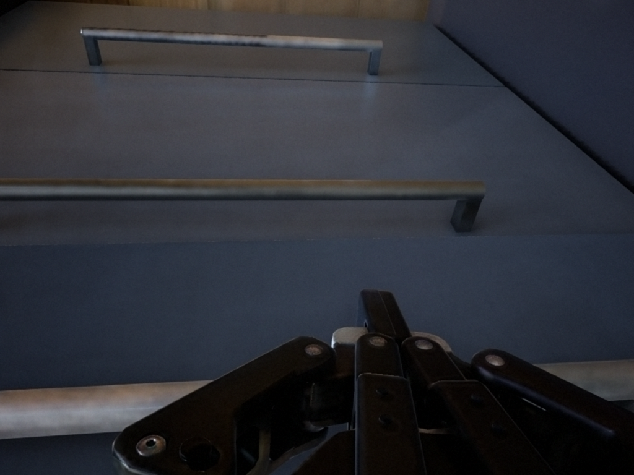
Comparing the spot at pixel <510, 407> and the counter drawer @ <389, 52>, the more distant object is the counter drawer @ <389, 52>.
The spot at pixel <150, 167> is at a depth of 13.4 in.
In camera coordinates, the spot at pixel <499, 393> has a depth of 4.6 in.
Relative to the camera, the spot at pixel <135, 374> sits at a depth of 7.3 in.
